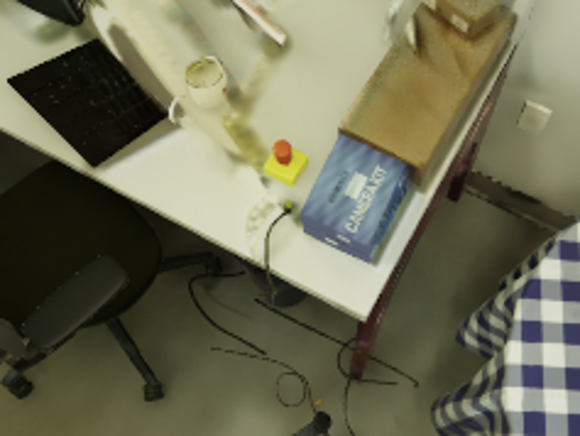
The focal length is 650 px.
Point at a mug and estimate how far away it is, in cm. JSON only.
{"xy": [211, 79], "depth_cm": 142.8}
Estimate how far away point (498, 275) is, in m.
2.092
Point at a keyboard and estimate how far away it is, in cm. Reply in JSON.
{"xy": [57, 86], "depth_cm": 140.4}
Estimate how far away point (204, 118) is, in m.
1.404
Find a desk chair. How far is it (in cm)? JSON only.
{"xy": [81, 231], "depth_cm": 163.1}
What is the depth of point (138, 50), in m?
1.465
